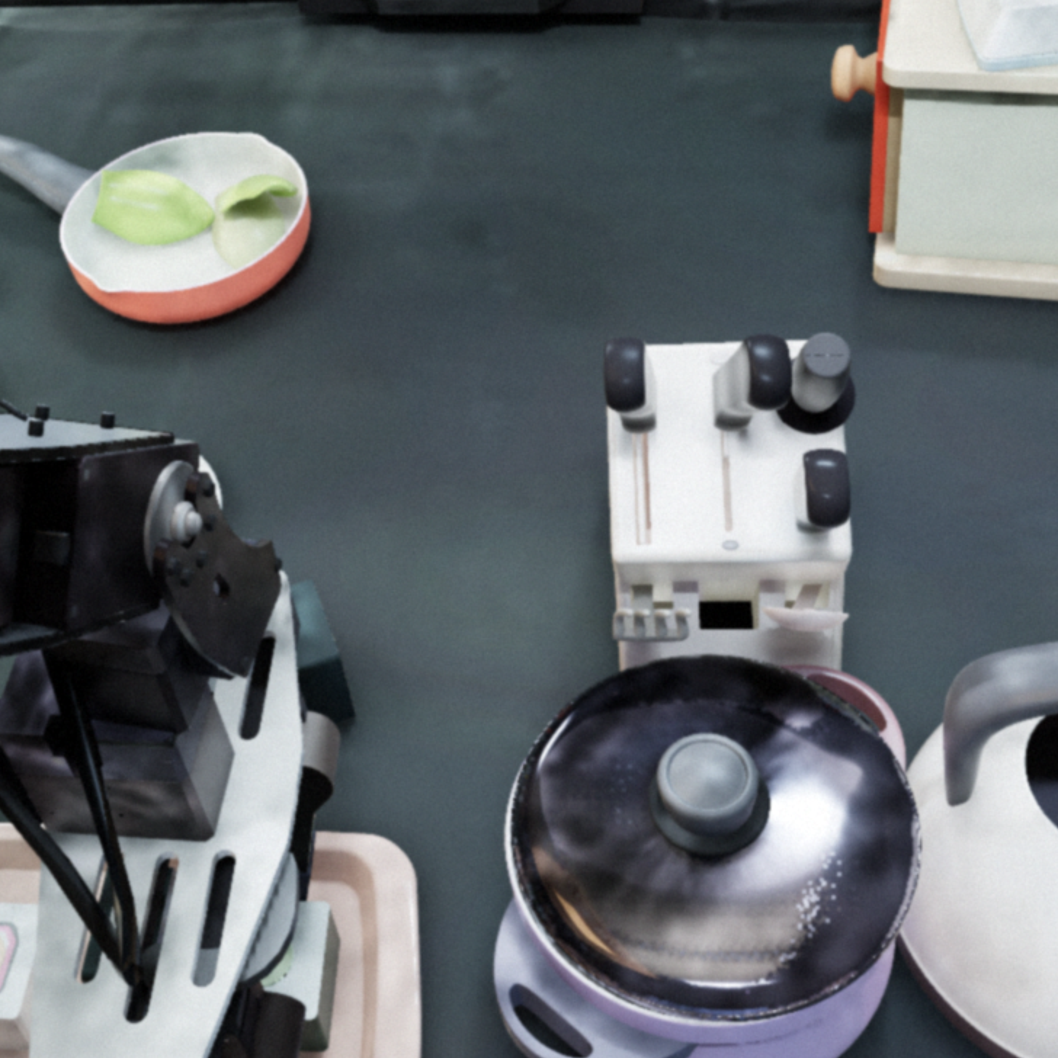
In the real world, how wide is the dark pot lid at (792, 813)?
Answer: 112 millimetres
how far away is the dark pot lid at (792, 813) from the camera in this shot
Answer: 473 millimetres
From this vantage point, how far off is the purple pot at (587, 1012)?
Answer: 464 millimetres
